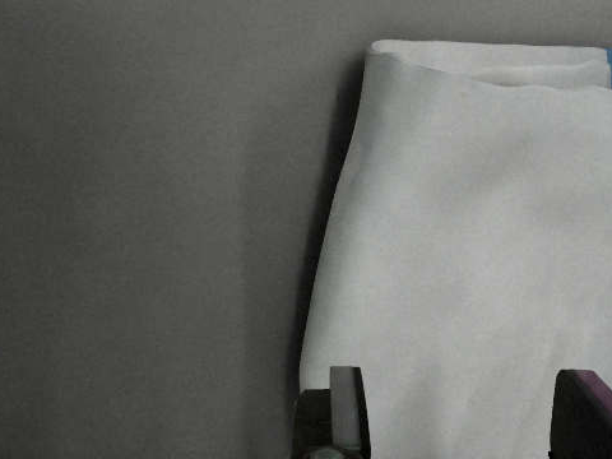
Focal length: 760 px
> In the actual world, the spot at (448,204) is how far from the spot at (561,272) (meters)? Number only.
0.058
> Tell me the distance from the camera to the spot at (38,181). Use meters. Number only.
0.198
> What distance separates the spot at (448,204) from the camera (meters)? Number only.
0.205
